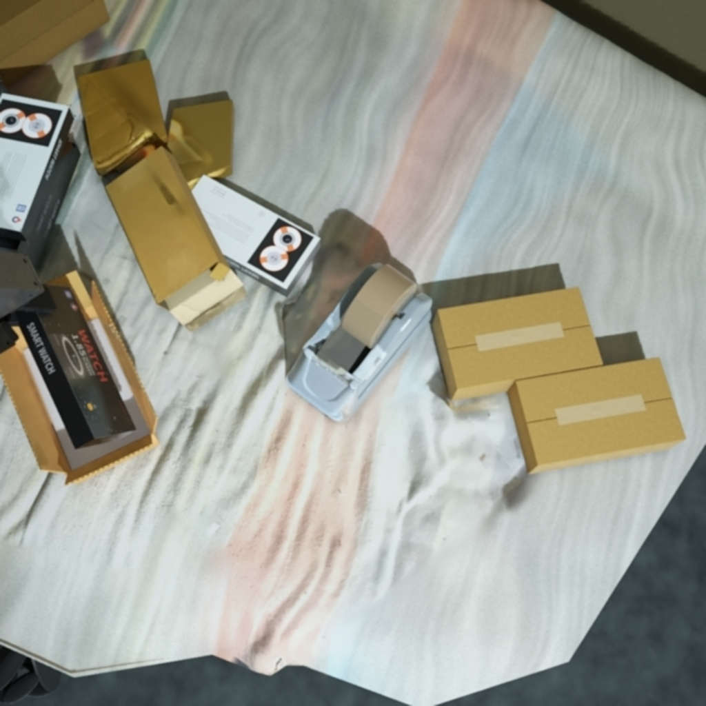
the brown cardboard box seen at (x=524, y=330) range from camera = 1.14 m.
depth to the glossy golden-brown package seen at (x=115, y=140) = 1.23 m.
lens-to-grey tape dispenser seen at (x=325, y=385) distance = 1.10 m.
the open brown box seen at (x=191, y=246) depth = 1.13 m.
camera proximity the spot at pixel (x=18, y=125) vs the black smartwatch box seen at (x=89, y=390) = The black smartwatch box seen at (x=89, y=390).
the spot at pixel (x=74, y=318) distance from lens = 1.02 m.
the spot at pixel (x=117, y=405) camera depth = 1.01 m.
